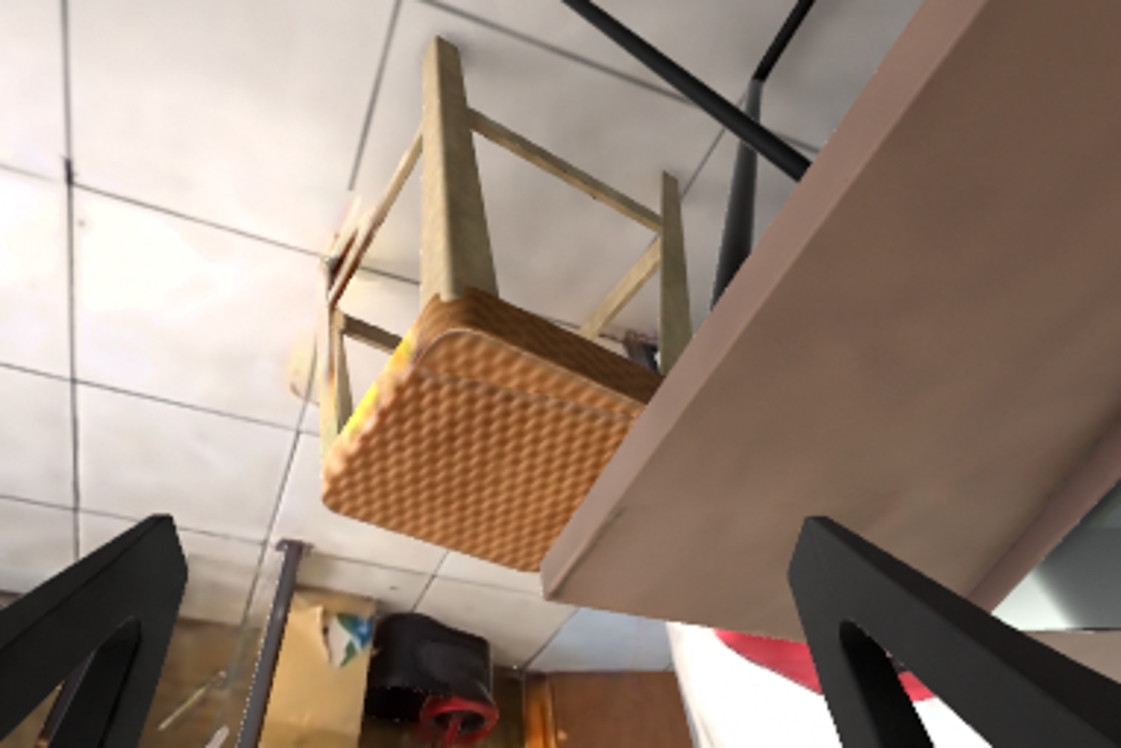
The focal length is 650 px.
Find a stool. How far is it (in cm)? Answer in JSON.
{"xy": [444, 456], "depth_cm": 59.1}
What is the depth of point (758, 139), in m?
0.507
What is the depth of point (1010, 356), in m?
0.170
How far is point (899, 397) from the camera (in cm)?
17.9
